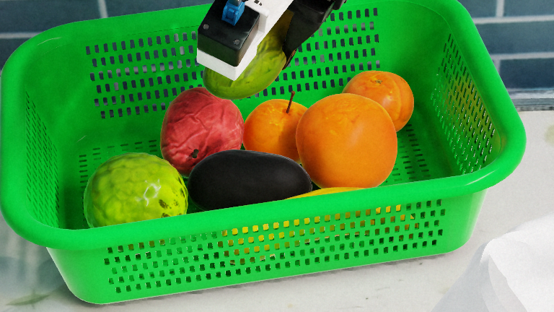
Please tell me the depth of the large orange at 336,138 as seen from the camera.
=> 98.7 cm
distance from camera to the green plastic basket at 42,193?
=> 97.3 cm
Tell me the distance from the camera to the spot at pixel 333,22.
=> 108.8 cm
Is the camera more than 80 cm away from the spot at pixel 71,11?
=> Yes
